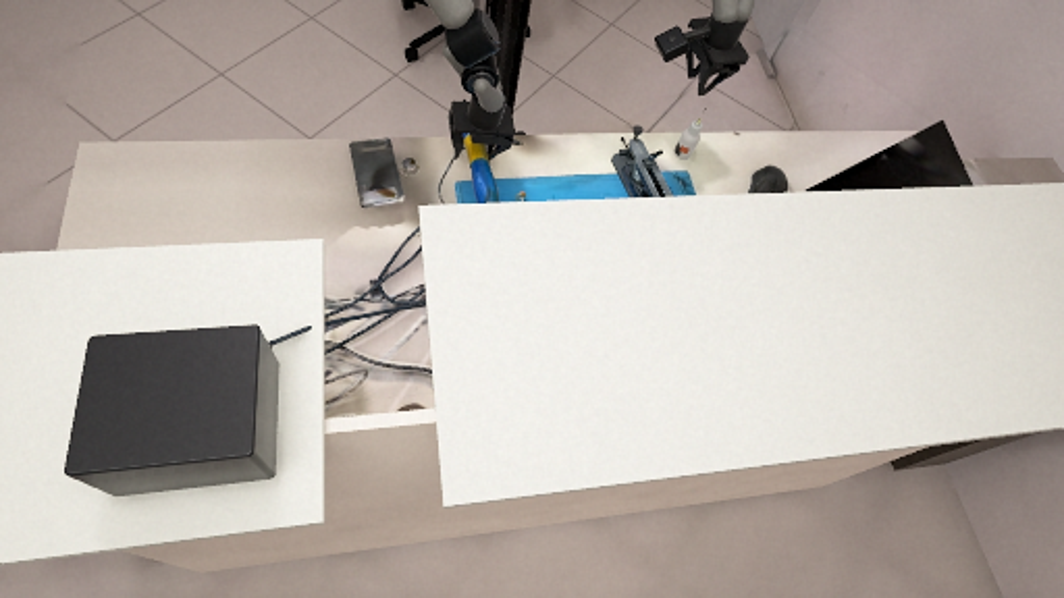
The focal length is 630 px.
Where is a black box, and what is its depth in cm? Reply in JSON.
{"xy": [140, 403], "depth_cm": 55.9}
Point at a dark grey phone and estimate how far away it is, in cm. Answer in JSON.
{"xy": [387, 189], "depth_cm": 108.8}
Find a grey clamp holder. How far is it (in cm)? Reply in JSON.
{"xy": [636, 154], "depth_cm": 115.8}
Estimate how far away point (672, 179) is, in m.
1.20
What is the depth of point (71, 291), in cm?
69.6
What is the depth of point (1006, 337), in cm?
85.4
